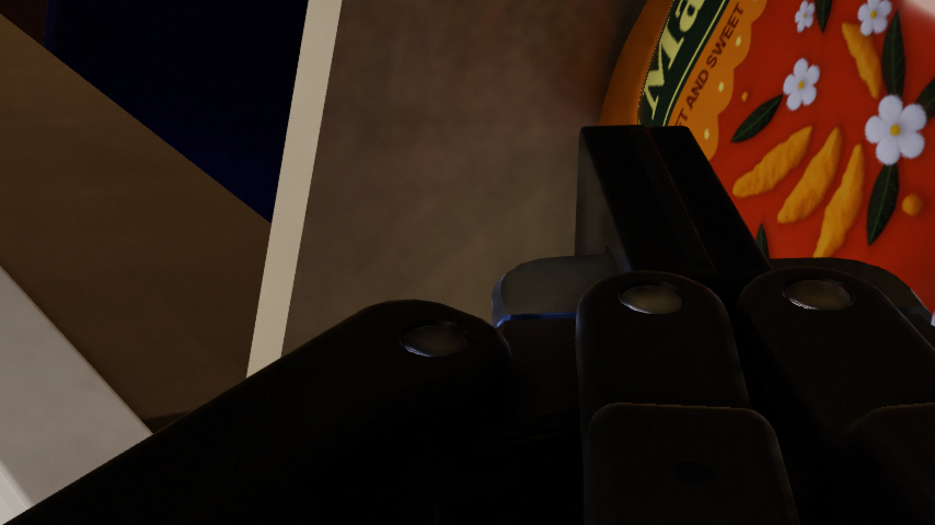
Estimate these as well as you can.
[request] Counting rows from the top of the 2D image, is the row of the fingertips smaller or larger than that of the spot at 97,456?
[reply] smaller
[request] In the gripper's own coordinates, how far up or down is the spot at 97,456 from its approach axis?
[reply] 11.7 centimetres down
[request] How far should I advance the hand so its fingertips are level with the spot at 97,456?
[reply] 12.3 centimetres
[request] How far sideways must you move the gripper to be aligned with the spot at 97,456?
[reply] 8.1 centimetres left
